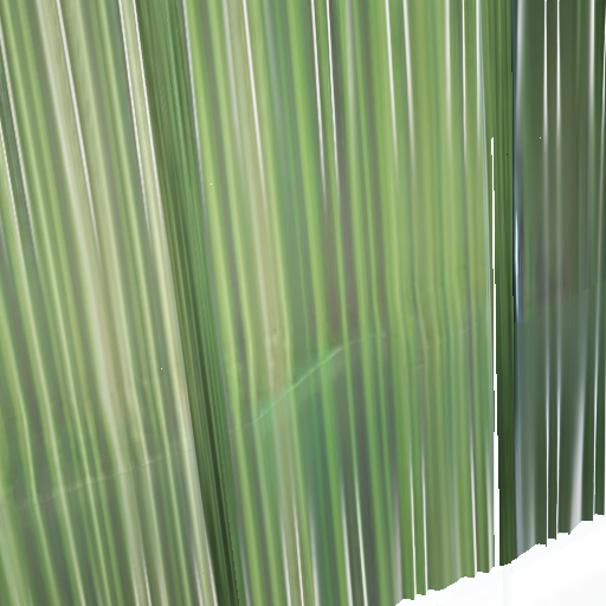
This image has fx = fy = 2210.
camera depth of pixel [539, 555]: 4.18 m.
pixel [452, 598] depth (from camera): 4.12 m.
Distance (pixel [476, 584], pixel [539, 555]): 0.14 m.
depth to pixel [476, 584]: 4.12 m.
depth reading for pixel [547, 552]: 4.18 m.
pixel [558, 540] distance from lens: 4.18 m.
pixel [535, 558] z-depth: 4.17 m.
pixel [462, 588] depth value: 4.11 m.
